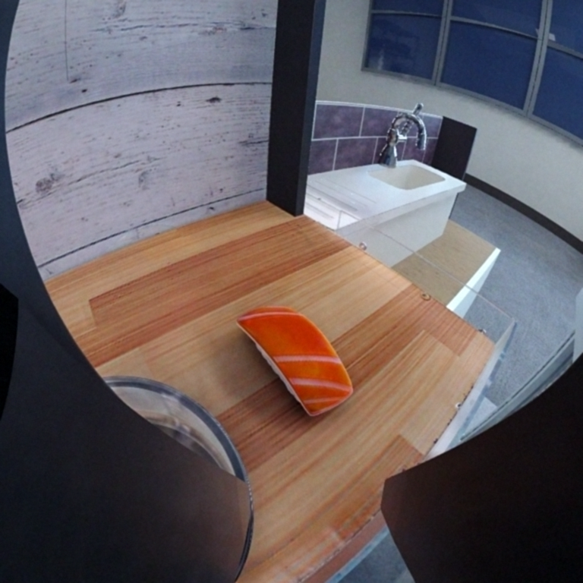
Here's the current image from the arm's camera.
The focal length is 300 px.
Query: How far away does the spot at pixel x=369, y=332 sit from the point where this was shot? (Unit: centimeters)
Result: 17.2 centimeters
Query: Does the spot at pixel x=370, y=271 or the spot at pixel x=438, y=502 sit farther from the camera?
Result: the spot at pixel x=370, y=271
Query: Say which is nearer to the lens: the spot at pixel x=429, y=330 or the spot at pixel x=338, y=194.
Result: the spot at pixel x=429, y=330
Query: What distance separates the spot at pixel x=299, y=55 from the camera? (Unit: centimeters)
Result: 18.2 centimeters
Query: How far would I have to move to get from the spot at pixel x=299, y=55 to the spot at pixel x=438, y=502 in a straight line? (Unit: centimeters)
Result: 26.6 centimeters
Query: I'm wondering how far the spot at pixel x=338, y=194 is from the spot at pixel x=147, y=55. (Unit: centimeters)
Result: 24.7 centimeters
